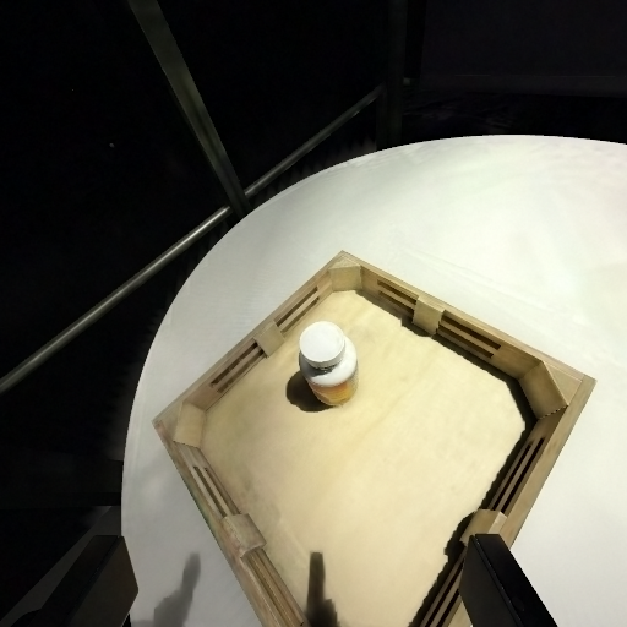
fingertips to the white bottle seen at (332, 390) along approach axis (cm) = 15.9
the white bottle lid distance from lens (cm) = 22.4
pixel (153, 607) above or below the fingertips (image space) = below
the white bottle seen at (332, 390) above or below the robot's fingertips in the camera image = above
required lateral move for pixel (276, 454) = left
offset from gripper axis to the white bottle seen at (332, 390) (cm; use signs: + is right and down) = 2.2, 5.9
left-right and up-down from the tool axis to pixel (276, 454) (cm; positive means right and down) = -3.5, 14.1
